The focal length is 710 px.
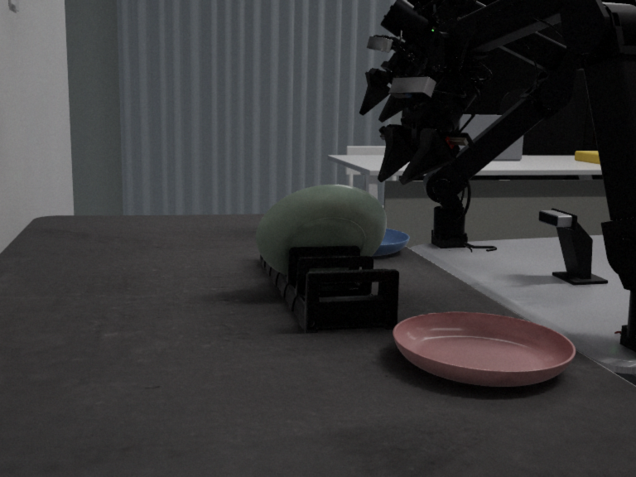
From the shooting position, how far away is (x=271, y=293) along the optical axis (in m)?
1.060

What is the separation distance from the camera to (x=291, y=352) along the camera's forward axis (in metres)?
0.819

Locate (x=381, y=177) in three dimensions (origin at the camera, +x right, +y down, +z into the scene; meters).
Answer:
(0.092, -0.088, 1.032)

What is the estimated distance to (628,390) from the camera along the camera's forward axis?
740mm

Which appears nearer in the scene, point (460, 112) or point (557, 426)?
point (557, 426)

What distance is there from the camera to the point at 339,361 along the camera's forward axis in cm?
79.5

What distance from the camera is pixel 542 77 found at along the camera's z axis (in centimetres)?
139.0

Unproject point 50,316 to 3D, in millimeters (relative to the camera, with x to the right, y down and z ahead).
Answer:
(-353, 103, 918)

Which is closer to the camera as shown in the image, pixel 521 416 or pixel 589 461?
pixel 589 461

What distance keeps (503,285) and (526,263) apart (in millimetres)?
166

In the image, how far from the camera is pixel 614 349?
85.1cm

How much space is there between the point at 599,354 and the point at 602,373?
0.190 feet

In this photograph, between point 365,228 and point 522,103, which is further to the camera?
point 522,103

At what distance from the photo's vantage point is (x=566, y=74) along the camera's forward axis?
1.307m

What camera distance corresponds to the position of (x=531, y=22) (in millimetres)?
913

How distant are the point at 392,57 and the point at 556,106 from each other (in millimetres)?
313

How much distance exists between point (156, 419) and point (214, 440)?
0.228ft
